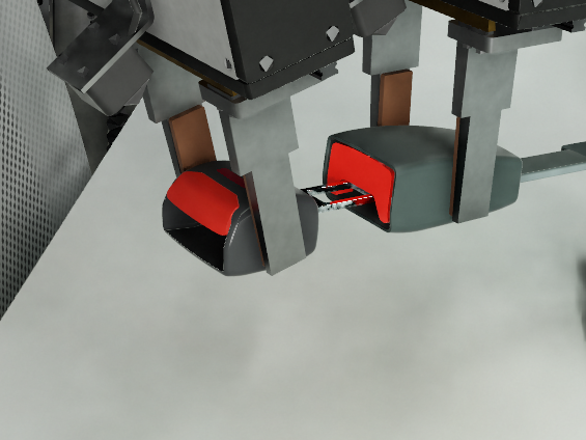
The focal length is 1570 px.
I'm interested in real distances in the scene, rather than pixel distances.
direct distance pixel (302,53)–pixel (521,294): 0.259 meters
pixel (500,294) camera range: 0.735 meters
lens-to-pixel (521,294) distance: 0.736 meters
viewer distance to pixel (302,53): 0.516 meters
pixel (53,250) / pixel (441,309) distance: 0.188 meters
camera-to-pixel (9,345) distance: 0.666 meters
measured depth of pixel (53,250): 0.756 meters
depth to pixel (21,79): 0.823 meters
